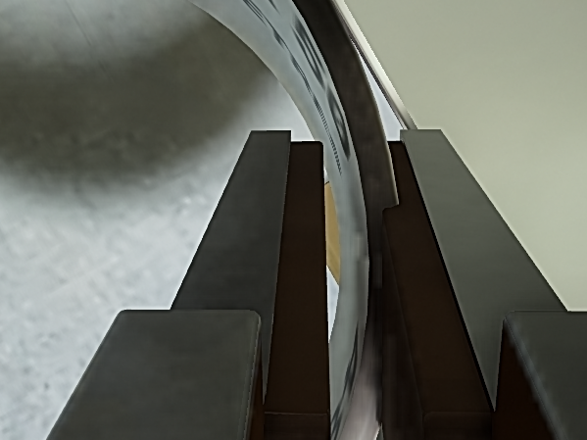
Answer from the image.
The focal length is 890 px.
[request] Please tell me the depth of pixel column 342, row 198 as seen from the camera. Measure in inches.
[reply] 3.7 inches.
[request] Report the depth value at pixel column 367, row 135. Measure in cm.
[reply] 6.5 centimetres.
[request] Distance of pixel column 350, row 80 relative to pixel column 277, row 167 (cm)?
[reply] 1.1 centimetres.
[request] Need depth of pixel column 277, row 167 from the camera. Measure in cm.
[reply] 7.3 centimetres.
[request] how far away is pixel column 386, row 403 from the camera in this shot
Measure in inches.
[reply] 2.4 inches.
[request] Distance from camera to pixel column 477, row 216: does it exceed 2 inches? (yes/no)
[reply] Yes.
